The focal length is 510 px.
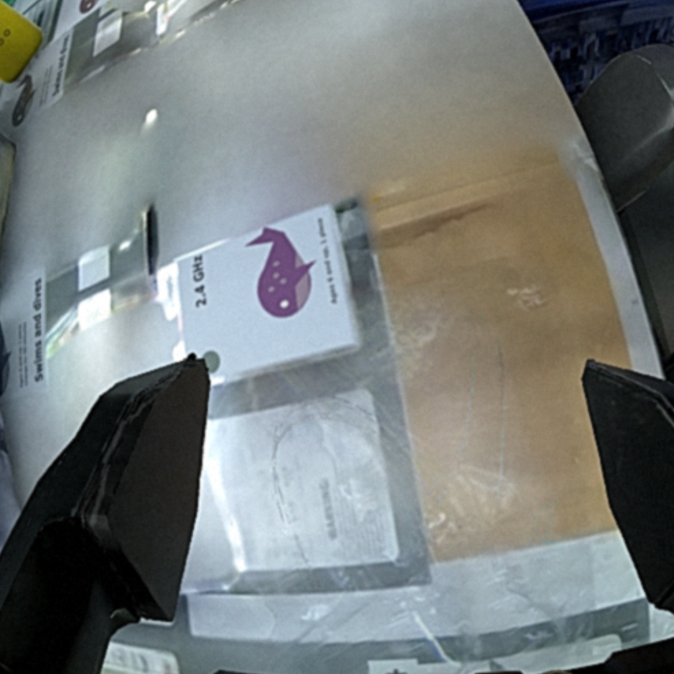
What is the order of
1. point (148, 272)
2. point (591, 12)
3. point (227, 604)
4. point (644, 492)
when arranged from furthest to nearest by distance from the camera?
point (591, 12) > point (148, 272) > point (227, 604) > point (644, 492)

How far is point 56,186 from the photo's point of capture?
0.380 m

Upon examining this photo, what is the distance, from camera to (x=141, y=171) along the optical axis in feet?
1.114

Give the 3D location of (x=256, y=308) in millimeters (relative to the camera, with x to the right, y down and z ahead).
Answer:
(-46, -16, 285)

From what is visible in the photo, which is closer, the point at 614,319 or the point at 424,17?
the point at 614,319

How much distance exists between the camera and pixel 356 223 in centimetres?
27.0

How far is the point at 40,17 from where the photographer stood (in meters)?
0.474

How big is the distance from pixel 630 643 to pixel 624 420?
0.633 feet

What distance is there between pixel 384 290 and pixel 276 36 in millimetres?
209

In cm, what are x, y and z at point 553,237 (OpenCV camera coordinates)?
(10.7, -4.9, 23.1)

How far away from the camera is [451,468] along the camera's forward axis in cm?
23.4

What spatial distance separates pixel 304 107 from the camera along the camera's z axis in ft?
0.967

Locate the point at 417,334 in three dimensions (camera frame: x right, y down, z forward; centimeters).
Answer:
(4.0, -0.1, 24.9)

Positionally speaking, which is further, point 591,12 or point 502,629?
point 591,12

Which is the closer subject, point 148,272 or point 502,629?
point 502,629

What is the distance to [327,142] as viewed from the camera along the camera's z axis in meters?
0.285

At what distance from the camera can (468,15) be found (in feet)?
0.864

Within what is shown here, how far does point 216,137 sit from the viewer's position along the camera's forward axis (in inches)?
12.49

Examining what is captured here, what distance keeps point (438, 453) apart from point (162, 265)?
209 mm

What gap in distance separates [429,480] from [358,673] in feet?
0.387

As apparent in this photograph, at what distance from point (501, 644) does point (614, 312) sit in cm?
17.2

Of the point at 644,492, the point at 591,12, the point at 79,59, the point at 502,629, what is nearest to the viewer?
the point at 644,492

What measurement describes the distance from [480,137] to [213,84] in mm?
199
